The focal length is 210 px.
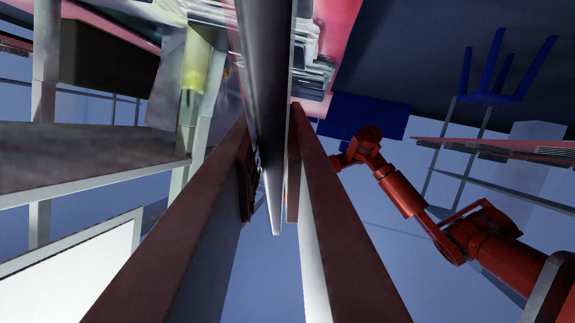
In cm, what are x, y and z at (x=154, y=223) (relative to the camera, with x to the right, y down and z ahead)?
(-87.2, 40.6, 139.8)

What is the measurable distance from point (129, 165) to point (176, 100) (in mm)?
289

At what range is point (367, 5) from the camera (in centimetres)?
157.4

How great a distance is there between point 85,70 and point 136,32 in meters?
0.304

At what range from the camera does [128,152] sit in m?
0.608

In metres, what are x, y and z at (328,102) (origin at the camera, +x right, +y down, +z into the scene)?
(0.308, -0.438, 1.599)

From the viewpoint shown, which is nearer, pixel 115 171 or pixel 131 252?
pixel 115 171

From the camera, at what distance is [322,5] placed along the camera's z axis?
0.405 m

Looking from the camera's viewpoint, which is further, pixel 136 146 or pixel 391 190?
pixel 136 146

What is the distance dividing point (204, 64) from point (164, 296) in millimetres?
726

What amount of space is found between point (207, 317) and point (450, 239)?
0.616 meters

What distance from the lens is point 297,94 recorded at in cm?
115.4

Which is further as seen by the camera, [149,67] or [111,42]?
[149,67]

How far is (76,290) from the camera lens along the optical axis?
1.366 feet

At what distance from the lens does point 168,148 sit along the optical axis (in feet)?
2.492

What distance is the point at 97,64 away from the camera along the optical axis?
40.23 inches

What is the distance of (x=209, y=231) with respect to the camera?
2.9 cm
